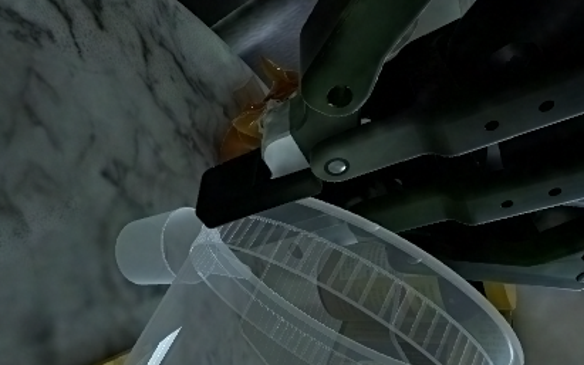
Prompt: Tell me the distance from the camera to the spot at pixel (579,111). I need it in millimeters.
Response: Its depth is about 90 mm.

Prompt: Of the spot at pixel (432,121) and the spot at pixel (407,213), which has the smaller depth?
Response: Closer: the spot at pixel (432,121)

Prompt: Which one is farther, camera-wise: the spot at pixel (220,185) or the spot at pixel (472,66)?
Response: The spot at pixel (220,185) lies farther out.

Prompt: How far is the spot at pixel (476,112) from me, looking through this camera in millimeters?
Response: 89 mm from the camera.

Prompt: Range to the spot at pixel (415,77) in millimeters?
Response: The depth is 103 mm.

